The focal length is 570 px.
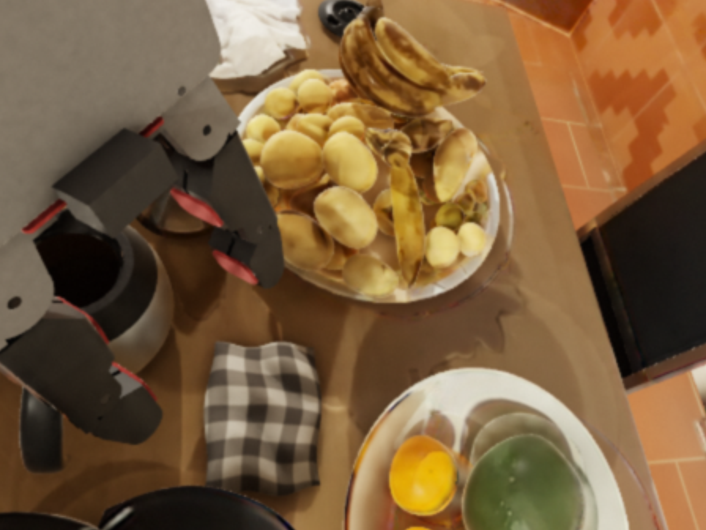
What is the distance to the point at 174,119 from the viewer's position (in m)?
0.292

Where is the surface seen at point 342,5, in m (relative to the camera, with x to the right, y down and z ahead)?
(-0.013, -0.382, 0.817)

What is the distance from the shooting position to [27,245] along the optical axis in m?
0.256

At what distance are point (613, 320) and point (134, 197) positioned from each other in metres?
0.927

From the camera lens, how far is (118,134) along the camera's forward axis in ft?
0.868

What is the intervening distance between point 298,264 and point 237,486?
0.197 m

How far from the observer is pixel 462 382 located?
0.527 meters

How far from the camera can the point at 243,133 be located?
642 mm

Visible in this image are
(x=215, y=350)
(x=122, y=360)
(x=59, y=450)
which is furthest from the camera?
(x=215, y=350)

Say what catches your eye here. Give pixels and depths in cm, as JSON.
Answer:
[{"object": "large potato", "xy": [289, 155], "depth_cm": 55.5}, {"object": "large green fruit", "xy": [536, 488], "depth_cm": 47.4}, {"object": "orange tangerine", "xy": [434, 469], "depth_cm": 49.8}, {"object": "chair", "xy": [679, 273], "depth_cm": 85.2}, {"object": "grey checked cloth", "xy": [278, 396], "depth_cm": 53.1}]

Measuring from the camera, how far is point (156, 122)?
28.0 centimetres

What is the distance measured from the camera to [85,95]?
245 millimetres

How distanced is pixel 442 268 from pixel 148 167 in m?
0.431

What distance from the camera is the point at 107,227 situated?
0.835ft

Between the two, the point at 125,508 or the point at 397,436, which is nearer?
the point at 125,508

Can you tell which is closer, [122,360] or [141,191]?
[141,191]

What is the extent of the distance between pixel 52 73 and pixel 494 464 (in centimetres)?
43.9

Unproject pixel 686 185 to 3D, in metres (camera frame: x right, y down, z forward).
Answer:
(0.532, -0.127, 0.853)
